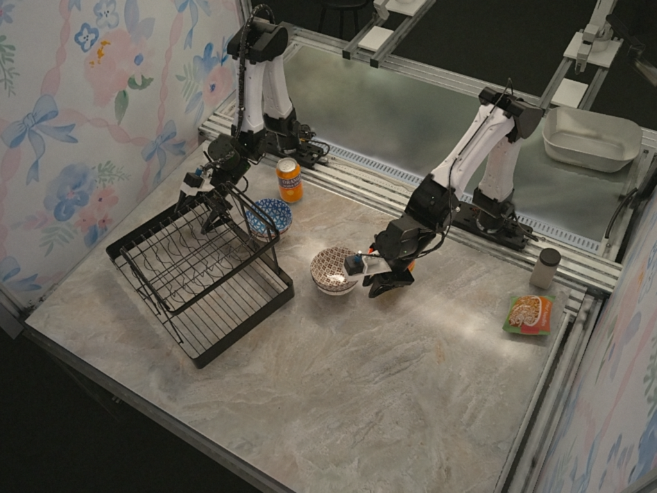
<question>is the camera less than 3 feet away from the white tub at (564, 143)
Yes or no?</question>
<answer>No</answer>
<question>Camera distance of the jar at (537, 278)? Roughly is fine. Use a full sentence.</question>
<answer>From the lens, the jar at (537, 278) is about 4 feet away.</answer>
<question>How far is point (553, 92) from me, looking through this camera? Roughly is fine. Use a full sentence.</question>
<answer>Point (553, 92) lies at roughly 6 feet from the camera.</answer>
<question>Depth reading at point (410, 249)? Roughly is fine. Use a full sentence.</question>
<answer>The camera is separated from point (410, 249) by 3 feet.</answer>
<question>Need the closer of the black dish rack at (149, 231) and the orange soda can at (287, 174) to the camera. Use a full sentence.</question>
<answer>Between the black dish rack at (149, 231) and the orange soda can at (287, 174), the one closer to the camera is the black dish rack.</answer>
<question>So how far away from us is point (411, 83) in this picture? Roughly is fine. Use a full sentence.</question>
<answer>From the lens, point (411, 83) is about 6 feet away.</answer>
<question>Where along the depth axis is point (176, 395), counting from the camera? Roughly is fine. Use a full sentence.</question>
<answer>The z-distance from the camera to point (176, 395) is 4 feet.</answer>
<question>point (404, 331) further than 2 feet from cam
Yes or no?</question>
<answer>Yes</answer>
